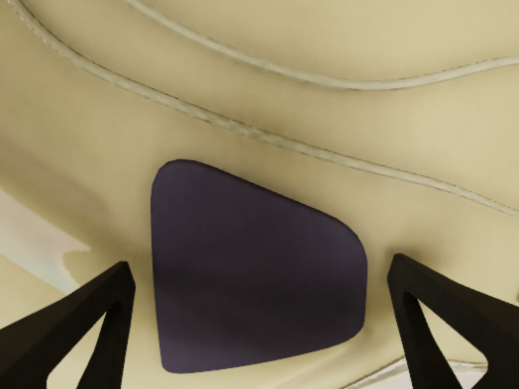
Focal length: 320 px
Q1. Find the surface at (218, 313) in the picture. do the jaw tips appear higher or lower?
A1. higher

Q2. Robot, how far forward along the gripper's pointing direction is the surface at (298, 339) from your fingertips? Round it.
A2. 1 cm

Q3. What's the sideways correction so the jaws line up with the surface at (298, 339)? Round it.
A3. 2 cm to the right

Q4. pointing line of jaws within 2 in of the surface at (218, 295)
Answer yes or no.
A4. yes

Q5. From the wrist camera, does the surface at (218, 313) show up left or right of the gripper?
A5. left

